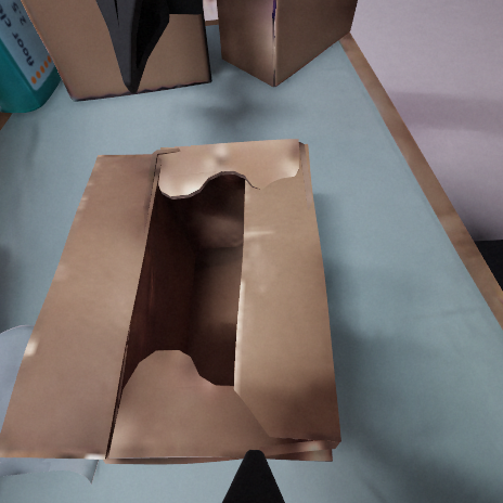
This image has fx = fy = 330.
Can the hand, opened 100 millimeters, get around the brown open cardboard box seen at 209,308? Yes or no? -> No.
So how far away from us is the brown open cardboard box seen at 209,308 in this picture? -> 338 millimeters from the camera.
